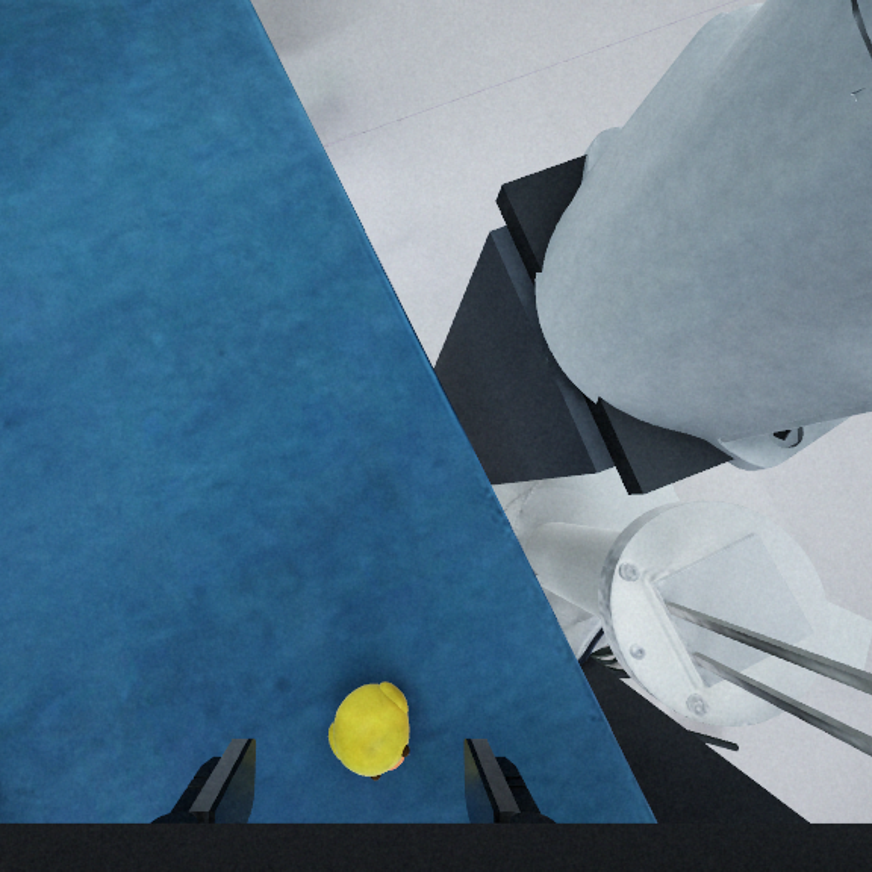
What is the two-direction offset between the gripper axis and the point at (568, 312)?
right 3.7 inches / up 6.8 inches
sideways move needed to align with the point at (516, 358)?
right 3.5 inches
Relative to where the hand is now, is the point at (468, 314) left or right?
right
What's the vertical misalignment between the gripper heading and the point at (516, 358), seen in the wrist cam?
up 6.7 inches
Give the straight-line distance between the yellow rubber duck and the tool tip.
around 1.4 inches
how far ahead along the gripper direction is the point at (468, 314)
around 5.9 inches
Given the gripper's current pointing direction, how far ahead of the fingertips is the point at (516, 358)?
around 4.0 inches
Along the gripper frame's vertical axis, how far is the point at (468, 314) from where the gripper points?
up 8.6 inches
